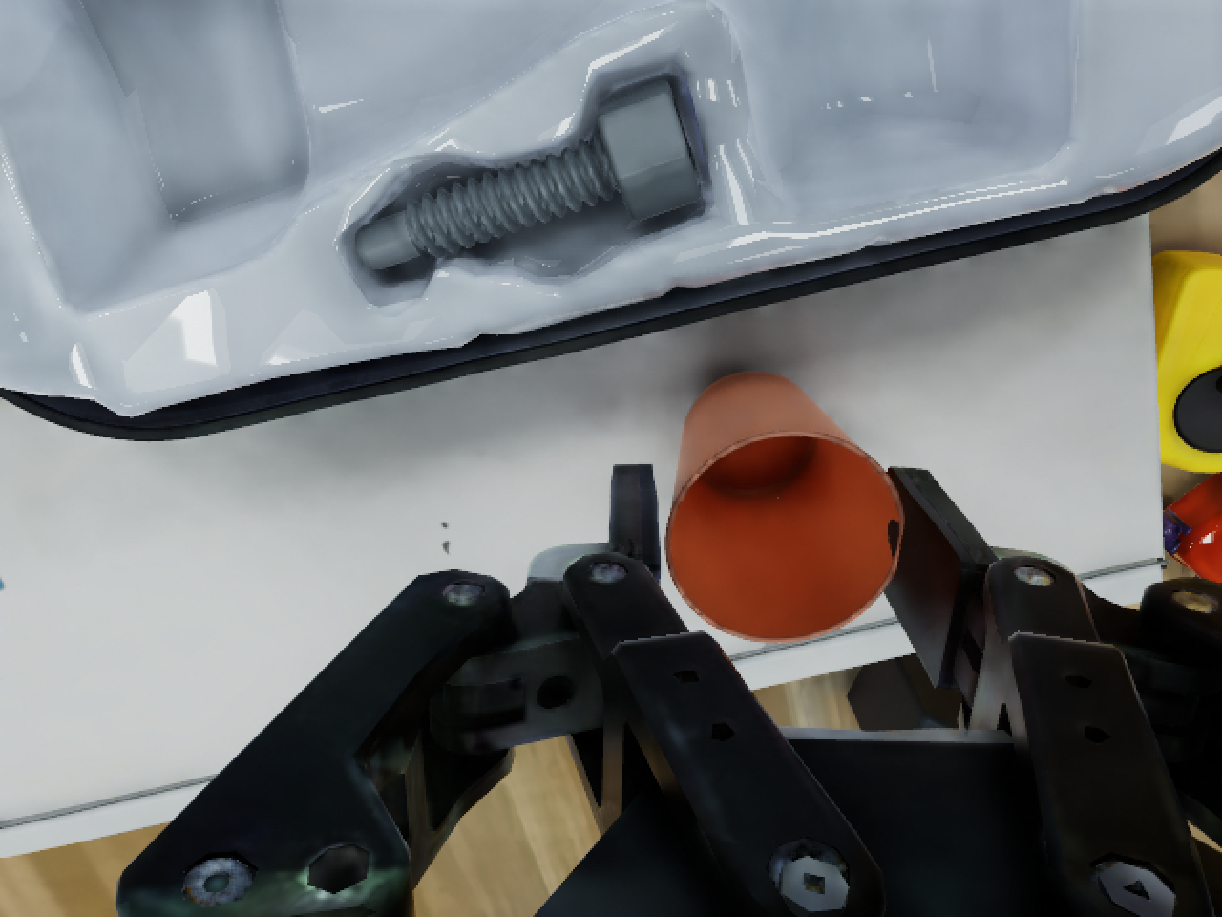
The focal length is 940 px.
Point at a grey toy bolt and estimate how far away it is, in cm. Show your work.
Location: (650, 161)
Opposite edges: (357, 247), (687, 137)
Apparent span = sqrt((687 - 357)**2 + (247 - 137)**2) = 348 px
Physical span ~ 5.2 cm
Distance = focal length * physical span / apparent span = 940 * 5.2 / 348 = 14.0 cm
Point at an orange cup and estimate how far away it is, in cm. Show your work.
Location: (841, 545)
Opposite edges: (765, 643), (807, 393)
Apparent span = sqrt((807 - 765)**2 + (643 - 393)**2) = 254 px
Physical span ~ 4.9 cm
Distance = focal length * physical span / apparent span = 940 * 4.9 / 254 = 18.1 cm
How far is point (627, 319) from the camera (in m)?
0.160
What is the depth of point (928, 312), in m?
0.198
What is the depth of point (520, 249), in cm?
14.7
